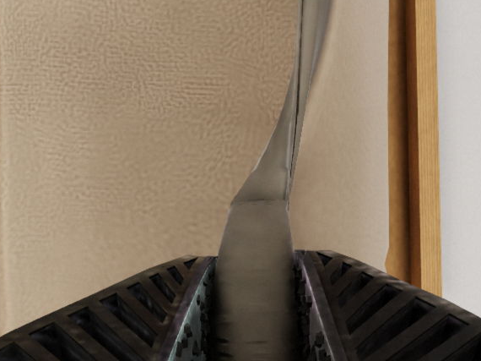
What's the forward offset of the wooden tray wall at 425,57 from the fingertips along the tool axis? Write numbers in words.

seven inches

